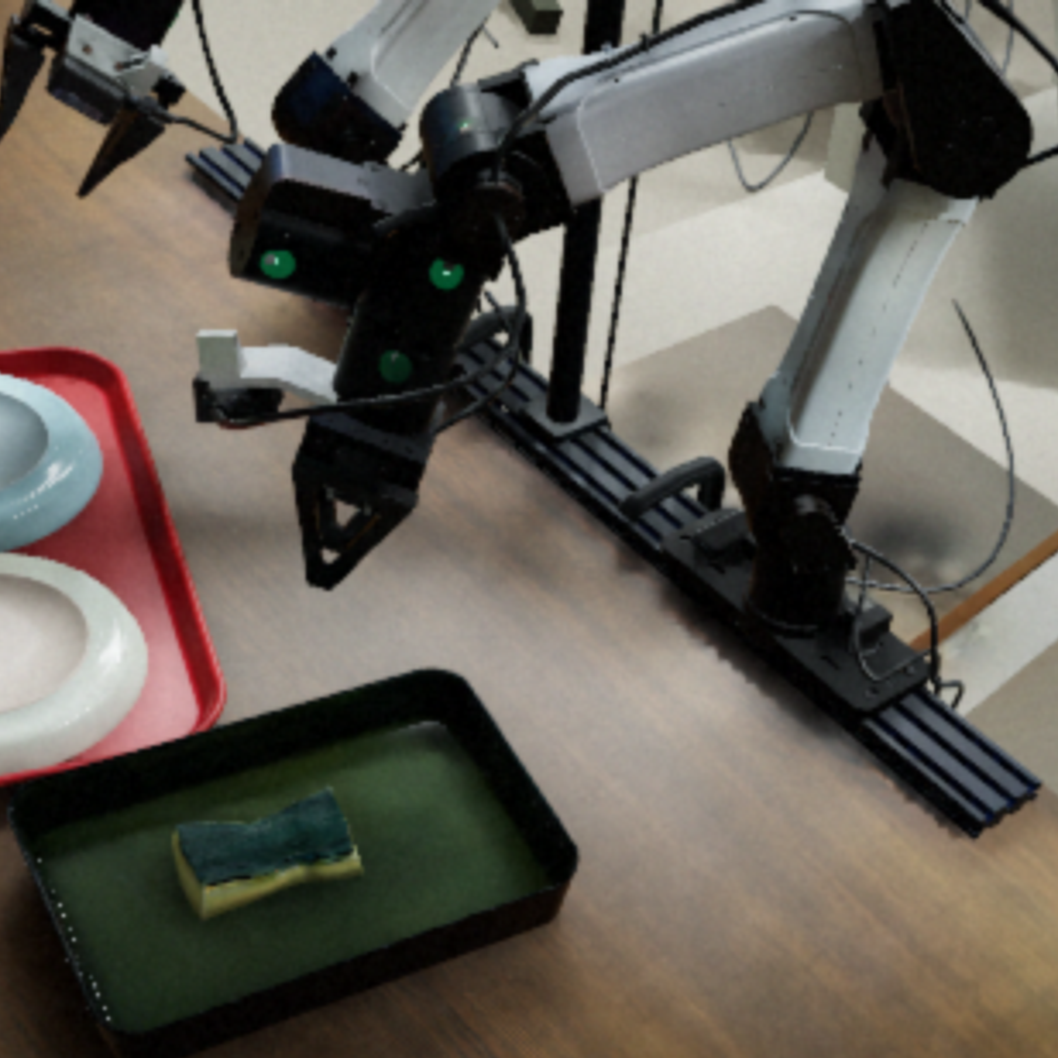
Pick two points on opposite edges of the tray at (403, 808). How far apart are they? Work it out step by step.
True size: about 26.6 cm
Opposite edges: (59, 937), (524, 766)
Size in the image = sqrt((524 - 59)^2 + (937 - 766)^2) = 495 px
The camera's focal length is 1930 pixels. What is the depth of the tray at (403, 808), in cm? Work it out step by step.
Depth = focal length * true size / size in the image = 1930 * 26.6 / 495 = 103.7 cm
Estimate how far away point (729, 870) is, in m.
1.138
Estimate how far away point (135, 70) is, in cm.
118.6
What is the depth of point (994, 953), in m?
1.125
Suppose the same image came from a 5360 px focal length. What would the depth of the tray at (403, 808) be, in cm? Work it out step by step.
Depth = focal length * true size / size in the image = 5360 * 26.6 / 495 = 288.0 cm
